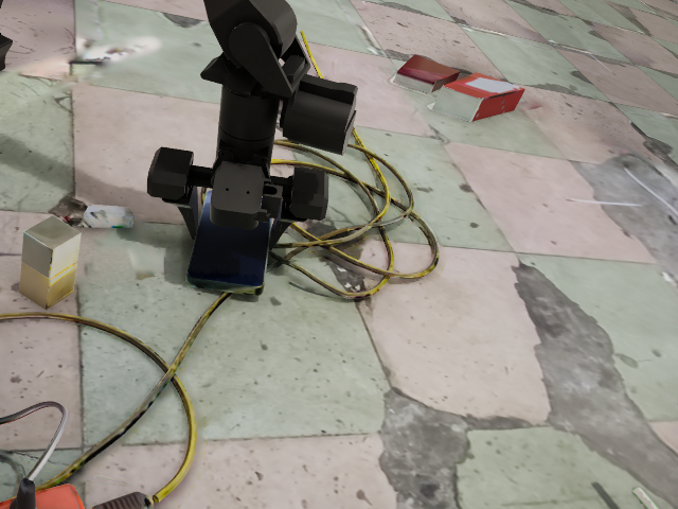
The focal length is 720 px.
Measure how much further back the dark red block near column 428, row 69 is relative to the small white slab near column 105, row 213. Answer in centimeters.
63.6 cm
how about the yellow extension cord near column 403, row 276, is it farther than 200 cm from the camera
No
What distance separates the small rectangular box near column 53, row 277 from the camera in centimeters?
65.5 cm
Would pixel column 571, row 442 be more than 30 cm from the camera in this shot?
Yes
